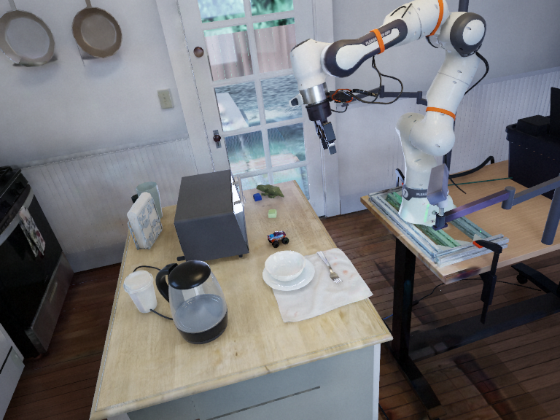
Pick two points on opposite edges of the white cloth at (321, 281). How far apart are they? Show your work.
Physical span ≈ 28.5 cm
Endpoints: (275, 298), (355, 269)
Apparent span = √((355 - 275)² + (298 - 269)²) = 85 px
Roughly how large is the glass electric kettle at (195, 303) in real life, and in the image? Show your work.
Physical span ≈ 23.0 cm
Endpoints: (177, 264), (212, 337)
Apparent span = √((212 - 177)² + (337 - 264)²) = 81 px
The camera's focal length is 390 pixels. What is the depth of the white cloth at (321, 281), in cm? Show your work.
Depth = focal length · physical span / apparent span = 390 · 28.5 / 85 = 130.8 cm
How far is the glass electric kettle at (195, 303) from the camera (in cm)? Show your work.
Depth = focal length · physical span / apparent span = 390 · 23.0 / 81 = 110.7 cm
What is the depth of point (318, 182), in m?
3.111
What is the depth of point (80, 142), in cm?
256.1
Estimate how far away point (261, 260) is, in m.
1.399
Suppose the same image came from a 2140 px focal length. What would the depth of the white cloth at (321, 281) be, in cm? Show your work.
Depth = focal length · physical span / apparent span = 2140 · 28.5 / 85 = 717.5 cm
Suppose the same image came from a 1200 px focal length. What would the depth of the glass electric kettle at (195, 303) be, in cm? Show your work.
Depth = focal length · physical span / apparent span = 1200 · 23.0 / 81 = 340.7 cm
